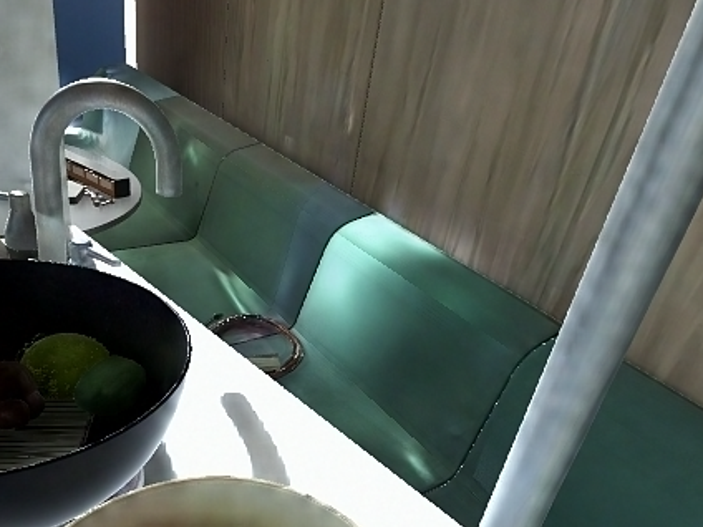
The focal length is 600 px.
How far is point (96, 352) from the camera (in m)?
0.32
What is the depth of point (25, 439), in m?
0.29
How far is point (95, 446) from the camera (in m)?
0.22
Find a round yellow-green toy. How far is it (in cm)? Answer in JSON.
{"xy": [92, 363], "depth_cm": 31.2}
